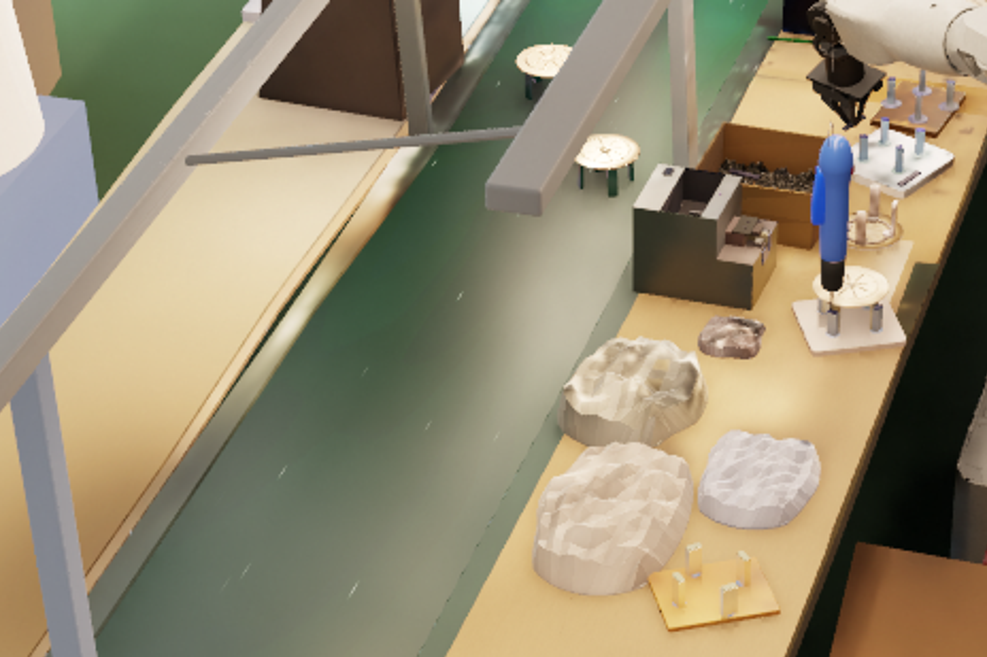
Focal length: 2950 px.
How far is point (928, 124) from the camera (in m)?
4.69
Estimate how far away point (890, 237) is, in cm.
443.6
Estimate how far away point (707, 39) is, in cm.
497.5
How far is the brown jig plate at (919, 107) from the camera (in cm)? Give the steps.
Physical span ≈ 11.3 cm
Edge pixels: (887, 94), (952, 117)
Span in the image = √((952 - 887)² + (117 - 94)²) = 69 px
Depth = focal length · physical span / span in the image = 2950 · 11.3 / 69 = 483.1 cm
